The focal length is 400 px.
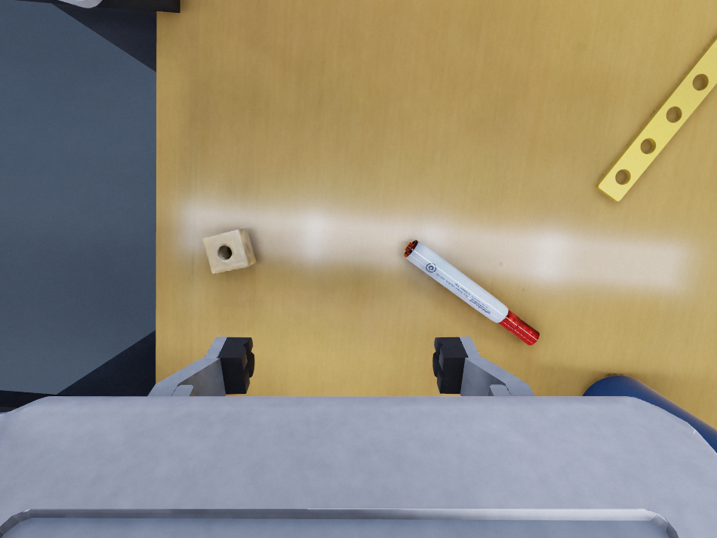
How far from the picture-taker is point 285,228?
341 mm

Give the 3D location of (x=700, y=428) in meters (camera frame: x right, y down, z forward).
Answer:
(0.232, 0.108, 0.279)

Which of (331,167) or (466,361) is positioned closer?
(466,361)

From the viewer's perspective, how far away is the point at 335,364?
36.2 cm

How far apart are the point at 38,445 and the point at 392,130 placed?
0.976ft

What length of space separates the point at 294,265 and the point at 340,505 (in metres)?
0.267

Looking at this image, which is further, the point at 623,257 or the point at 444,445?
the point at 623,257

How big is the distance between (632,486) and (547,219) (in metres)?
0.280

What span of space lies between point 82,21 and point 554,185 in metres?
0.461

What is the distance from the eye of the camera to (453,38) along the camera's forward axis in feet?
1.046

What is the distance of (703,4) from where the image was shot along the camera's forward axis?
31.8 cm

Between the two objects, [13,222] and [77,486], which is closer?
[77,486]

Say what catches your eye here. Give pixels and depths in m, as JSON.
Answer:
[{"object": "beige wooden block", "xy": [235, 243], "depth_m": 0.318}]

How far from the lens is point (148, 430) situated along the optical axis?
0.358 ft

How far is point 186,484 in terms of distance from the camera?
9.5cm

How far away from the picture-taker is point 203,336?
356 millimetres

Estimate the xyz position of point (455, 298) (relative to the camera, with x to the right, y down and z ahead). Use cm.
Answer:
(8.4, 2.6, 35.4)

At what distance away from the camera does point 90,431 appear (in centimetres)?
10.8
